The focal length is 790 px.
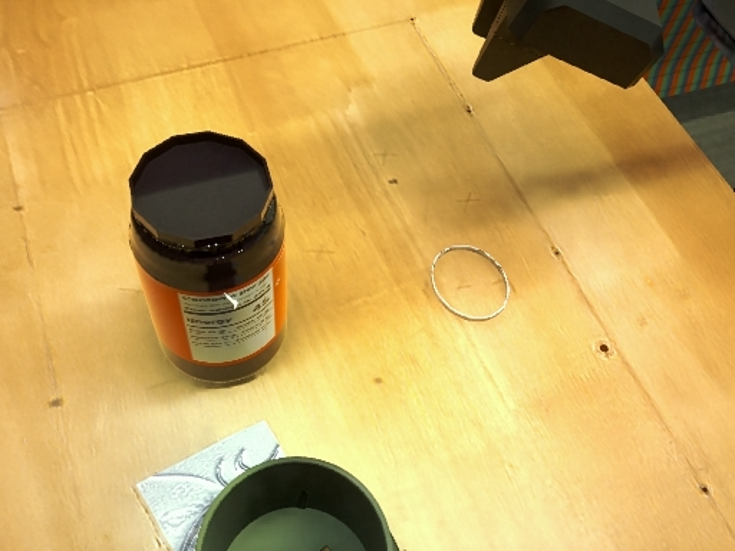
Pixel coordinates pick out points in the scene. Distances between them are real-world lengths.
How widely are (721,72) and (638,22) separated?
1.505m

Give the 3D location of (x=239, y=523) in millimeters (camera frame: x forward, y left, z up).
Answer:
(365, 59, -115)

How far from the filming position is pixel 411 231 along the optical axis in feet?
1.611

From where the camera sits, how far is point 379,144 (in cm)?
53.0

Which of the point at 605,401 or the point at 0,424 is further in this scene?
the point at 605,401

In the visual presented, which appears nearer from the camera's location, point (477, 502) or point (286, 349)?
point (477, 502)

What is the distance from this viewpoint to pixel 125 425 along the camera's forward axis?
40.6 cm

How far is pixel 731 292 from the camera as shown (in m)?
0.485

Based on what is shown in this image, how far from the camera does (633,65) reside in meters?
0.315

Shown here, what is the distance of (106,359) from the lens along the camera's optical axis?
42.6cm

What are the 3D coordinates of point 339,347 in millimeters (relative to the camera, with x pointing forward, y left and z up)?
(441, 16, -41)

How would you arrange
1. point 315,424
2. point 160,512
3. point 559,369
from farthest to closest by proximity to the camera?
point 559,369, point 315,424, point 160,512

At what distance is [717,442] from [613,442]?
58mm

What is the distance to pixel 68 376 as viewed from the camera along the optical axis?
1.373ft

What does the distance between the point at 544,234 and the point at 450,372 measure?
12.0cm

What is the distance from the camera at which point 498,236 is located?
1.623 ft

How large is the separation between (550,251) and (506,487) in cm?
15.7
